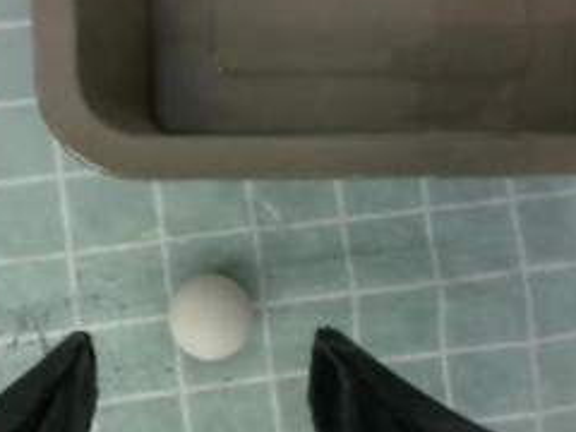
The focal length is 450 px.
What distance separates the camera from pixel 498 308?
271 millimetres

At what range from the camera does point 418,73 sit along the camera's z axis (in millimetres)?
266

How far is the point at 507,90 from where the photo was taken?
27.9 cm

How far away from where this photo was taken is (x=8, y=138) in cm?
20.8

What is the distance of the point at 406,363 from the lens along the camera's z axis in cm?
26.0

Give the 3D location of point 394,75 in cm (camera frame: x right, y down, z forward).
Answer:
(5.2, -7.3, 26.3)

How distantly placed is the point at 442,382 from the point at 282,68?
0.190 meters

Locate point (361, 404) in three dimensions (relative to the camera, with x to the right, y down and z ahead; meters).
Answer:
(0.013, 0.037, 0.090)

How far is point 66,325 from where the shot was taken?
0.208 metres

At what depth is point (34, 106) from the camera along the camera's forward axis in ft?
0.698

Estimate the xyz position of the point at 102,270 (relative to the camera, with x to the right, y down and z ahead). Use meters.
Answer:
(-0.097, 0.028, 0.216)

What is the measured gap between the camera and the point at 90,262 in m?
0.214

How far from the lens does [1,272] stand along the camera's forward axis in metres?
0.203
